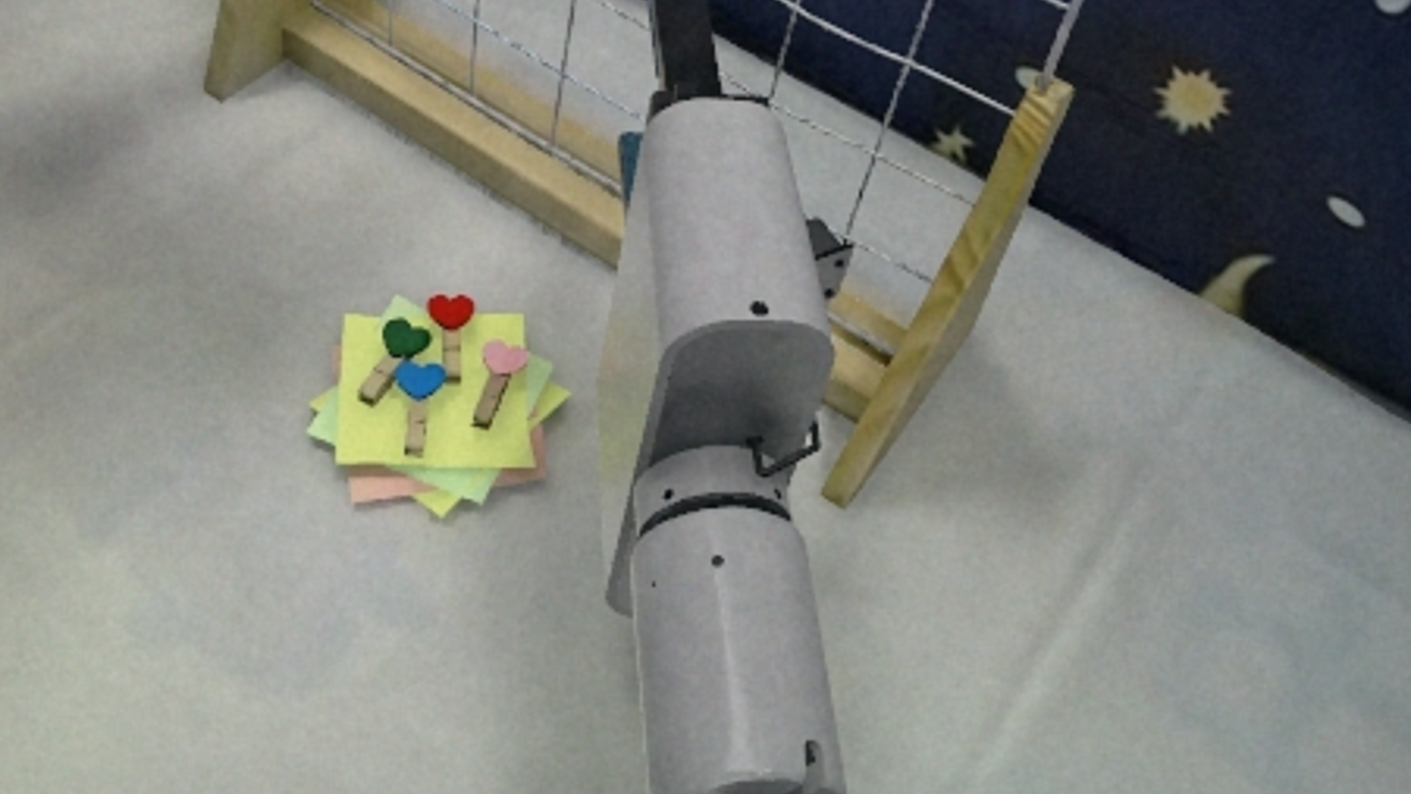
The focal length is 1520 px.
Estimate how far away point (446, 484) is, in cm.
60.3
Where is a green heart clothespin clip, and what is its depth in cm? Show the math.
Position in the image: (399, 340)
Endpoints: (357, 391), (415, 326)
Size in pixels = √((415 - 357)² + (391 - 326)²) = 87 px
True size ≈ 3.7 cm
Distance = focal length × true size / size in pixels = 1520 × 3.7 / 87 = 64.6 cm
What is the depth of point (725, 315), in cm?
39.9
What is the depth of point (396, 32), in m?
0.750
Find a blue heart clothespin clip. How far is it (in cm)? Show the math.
Position in the image: (418, 375)
Endpoints: (420, 364), (420, 458)
Size in pixels = 458 - 364 = 94 px
True size ≈ 4.0 cm
Distance = focal length × true size / size in pixels = 1520 × 4.0 / 94 = 64.7 cm
